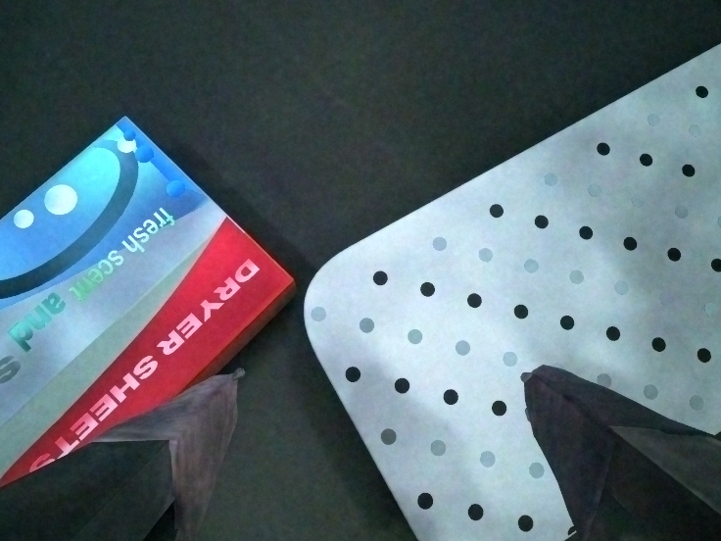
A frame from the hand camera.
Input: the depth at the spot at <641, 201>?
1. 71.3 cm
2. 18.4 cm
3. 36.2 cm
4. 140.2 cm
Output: 2
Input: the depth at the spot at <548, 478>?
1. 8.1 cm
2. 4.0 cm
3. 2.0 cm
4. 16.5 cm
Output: 4
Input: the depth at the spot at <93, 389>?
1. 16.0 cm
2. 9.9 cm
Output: 1
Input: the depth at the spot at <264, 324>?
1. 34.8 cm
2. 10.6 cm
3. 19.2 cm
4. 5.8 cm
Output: 3
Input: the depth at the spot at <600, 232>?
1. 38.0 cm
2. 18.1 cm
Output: 2
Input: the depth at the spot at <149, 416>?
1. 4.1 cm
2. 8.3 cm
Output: 2
